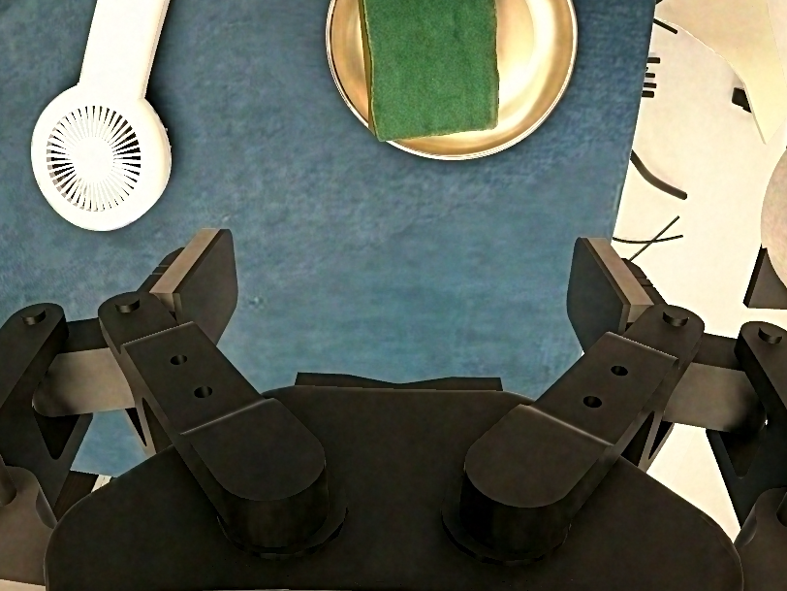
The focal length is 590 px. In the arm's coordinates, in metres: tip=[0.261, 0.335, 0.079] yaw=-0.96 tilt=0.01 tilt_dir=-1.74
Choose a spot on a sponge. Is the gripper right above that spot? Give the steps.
Sponge: at (440, 7)
Spot straight below the gripper: (404, 122)
Error right in the picture ≈ 0.017 m
Error up in the picture ≈ 0.060 m
Picture right, in the arm's axes = (cos(yaw), sin(yaw)) = (cos(-0.96), sin(-0.96)) = (0.574, -0.819)
Picture up, in the arm's axes = (-sin(yaw), cos(yaw)) = (0.819, 0.574)
Move = error right × picture right + error up × picture up = 0.017 × (0.574, -0.819) + 0.060 × (0.819, 0.574) = (0.059, 0.021) m
Goal = tip + move = (0.261, 0.335) + (0.059, 0.021) = (0.320, 0.356) m
Length of the move = √(0.059² + 0.021²) = 0.063 m
Lined up (within 0.02 m)? 0.063 ≥ 0.02, so no
